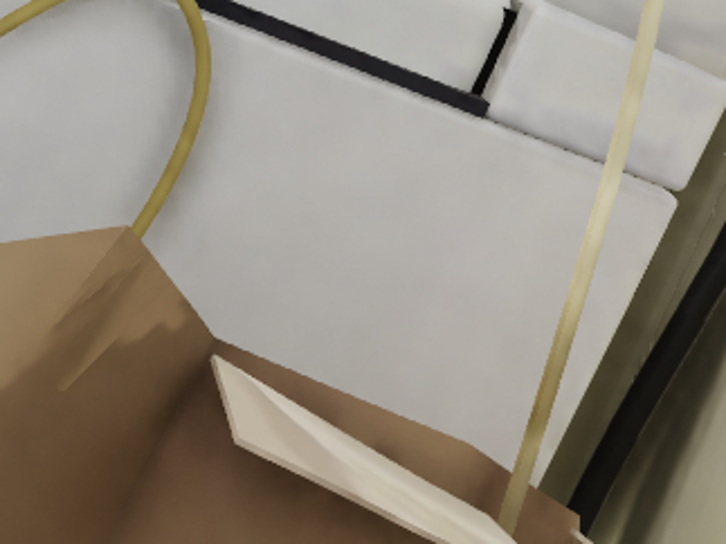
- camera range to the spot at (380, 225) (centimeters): 60.3
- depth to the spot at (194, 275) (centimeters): 59.3
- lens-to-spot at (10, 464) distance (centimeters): 27.3
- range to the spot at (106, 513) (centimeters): 30.0
